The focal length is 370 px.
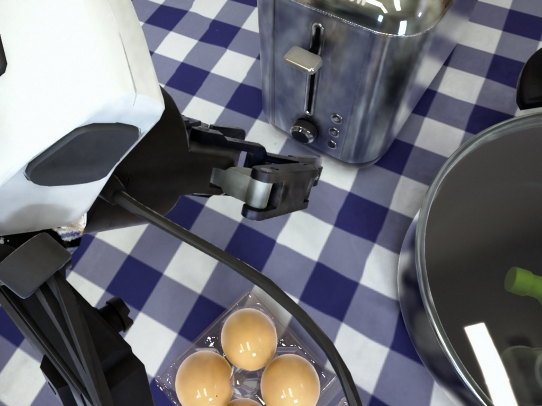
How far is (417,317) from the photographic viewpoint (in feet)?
0.881

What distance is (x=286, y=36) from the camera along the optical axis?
0.298m

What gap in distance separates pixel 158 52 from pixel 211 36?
73mm

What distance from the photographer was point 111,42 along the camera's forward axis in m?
0.088

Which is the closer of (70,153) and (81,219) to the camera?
(70,153)

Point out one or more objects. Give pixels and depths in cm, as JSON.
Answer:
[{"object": "egg", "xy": [304, 389], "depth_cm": 26.0}]

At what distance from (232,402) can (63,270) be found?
179mm

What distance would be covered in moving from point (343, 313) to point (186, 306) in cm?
14.6

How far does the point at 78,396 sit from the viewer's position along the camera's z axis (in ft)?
0.451

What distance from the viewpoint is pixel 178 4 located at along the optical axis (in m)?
0.524

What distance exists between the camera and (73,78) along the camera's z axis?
86 mm

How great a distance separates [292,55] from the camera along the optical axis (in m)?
0.278

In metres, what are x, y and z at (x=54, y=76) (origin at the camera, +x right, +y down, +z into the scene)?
(-0.051, -0.029, 0.087)

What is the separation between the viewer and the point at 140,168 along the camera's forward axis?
15.2cm

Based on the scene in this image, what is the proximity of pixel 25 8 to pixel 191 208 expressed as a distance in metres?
0.308

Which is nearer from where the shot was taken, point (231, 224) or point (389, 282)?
point (389, 282)

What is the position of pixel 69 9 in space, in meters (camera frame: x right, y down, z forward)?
(-0.046, -0.045, 0.086)

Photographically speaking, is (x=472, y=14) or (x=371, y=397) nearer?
(x=371, y=397)
